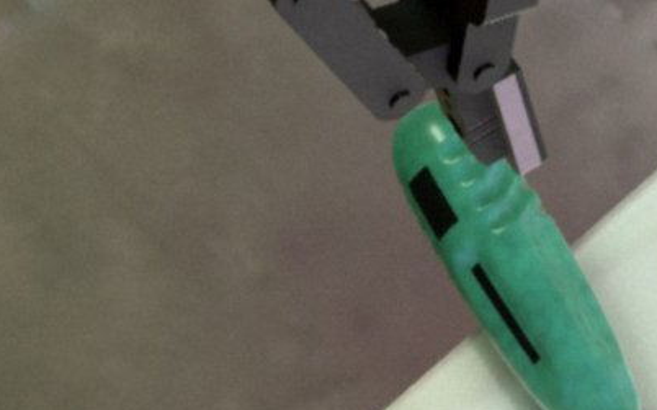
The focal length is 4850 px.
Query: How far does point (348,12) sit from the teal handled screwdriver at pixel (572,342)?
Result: 18.8 centimetres.
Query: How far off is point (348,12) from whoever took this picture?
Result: 91.7 centimetres.
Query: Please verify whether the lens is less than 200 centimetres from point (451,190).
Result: Yes.
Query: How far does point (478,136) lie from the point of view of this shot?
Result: 97.8 centimetres.
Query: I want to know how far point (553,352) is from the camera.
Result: 108.5 centimetres.
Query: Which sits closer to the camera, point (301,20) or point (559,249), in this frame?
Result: Point (301,20).
